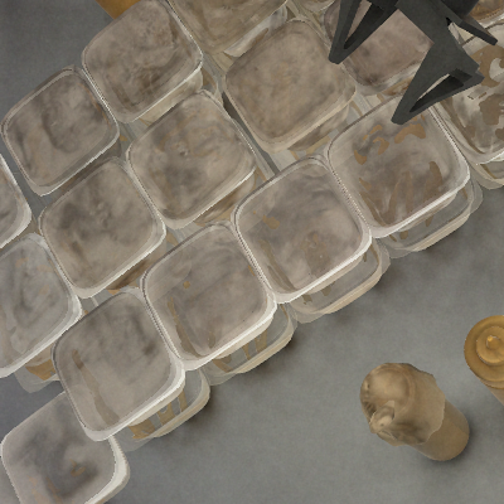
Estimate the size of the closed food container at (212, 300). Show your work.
True size ≈ 12.0 cm
Opposite edges: (177, 245), (237, 348)
Apparent size = √((237 - 177)² + (348 - 245)²) = 119 px
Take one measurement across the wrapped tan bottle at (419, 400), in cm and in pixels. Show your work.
True size ≈ 6.8 cm
Opposite edges: (399, 445), (432, 374)
Apparent size = √((432 - 399)² + (445 - 374)²) = 78 px
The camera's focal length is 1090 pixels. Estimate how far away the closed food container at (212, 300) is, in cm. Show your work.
Distance = focal length · true size / apparent size = 1090 · 12.0 / 119 = 109.9 cm
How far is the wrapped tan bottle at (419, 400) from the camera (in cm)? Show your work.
Distance = focal length · true size / apparent size = 1090 · 6.8 / 78 = 95.0 cm
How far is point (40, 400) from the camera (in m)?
1.221
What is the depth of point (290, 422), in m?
1.126
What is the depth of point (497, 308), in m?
1.105
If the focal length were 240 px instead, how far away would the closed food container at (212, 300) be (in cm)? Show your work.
Distance = focal length · true size / apparent size = 240 · 12.0 / 119 = 24.2 cm
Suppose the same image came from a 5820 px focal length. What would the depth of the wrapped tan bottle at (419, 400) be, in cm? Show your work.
Distance = focal length · true size / apparent size = 5820 · 6.8 / 78 = 507.4 cm
